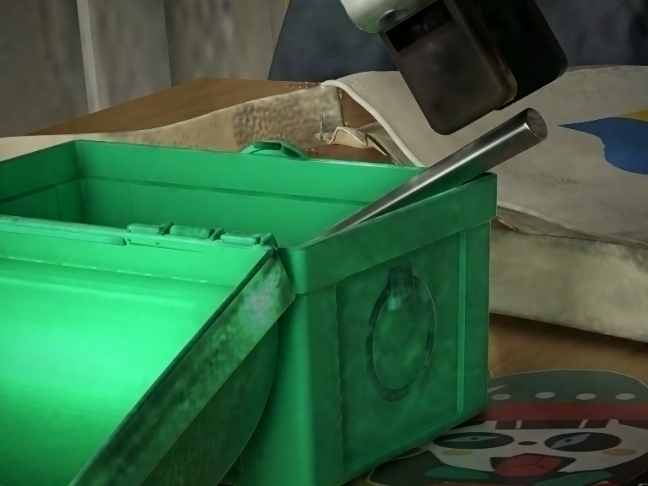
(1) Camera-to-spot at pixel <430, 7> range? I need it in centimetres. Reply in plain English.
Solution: 50.9 centimeters, roughly.
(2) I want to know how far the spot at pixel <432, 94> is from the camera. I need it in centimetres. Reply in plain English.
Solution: Its depth is about 50.8 centimeters.
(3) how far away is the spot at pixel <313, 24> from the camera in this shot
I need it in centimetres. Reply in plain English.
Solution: Roughly 118.8 centimeters.
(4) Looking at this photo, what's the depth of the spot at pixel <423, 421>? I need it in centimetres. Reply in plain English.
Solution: About 52.7 centimeters from the camera.
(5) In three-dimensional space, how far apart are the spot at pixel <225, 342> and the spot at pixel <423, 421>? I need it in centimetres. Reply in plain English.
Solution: I get 8.0 centimeters.
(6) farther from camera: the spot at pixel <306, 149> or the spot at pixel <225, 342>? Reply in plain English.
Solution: Farther: the spot at pixel <306, 149>
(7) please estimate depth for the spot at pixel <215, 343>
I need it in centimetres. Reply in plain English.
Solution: About 46.1 centimeters from the camera.
